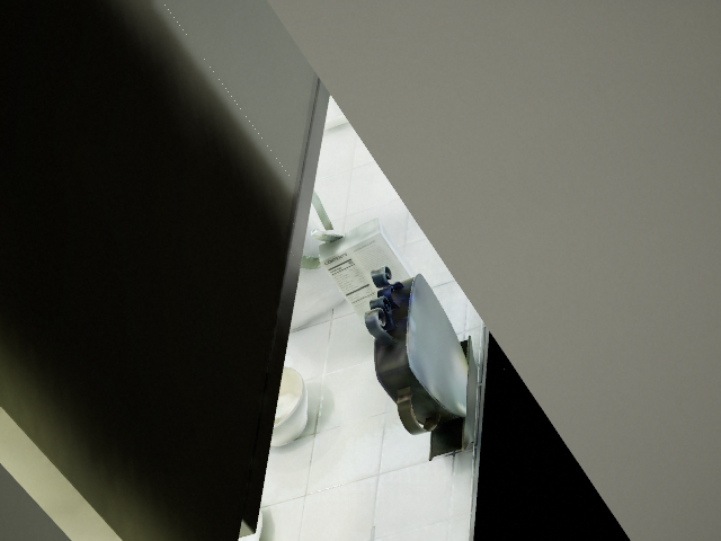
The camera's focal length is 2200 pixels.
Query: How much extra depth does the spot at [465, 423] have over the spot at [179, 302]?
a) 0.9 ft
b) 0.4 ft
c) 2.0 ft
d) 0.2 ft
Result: c
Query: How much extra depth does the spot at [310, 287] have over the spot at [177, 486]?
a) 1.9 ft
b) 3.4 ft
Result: b
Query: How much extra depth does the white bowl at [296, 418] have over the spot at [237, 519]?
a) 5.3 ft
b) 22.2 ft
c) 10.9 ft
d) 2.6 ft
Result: d
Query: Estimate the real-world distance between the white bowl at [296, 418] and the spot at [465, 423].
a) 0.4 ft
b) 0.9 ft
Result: b
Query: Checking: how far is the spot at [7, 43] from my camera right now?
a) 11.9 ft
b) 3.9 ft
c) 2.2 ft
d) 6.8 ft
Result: d
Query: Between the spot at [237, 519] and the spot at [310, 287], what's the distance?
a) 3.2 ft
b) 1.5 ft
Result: a
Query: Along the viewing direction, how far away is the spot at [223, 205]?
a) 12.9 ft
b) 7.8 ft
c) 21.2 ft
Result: b
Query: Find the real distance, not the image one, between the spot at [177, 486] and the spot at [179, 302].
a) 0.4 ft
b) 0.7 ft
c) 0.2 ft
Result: b
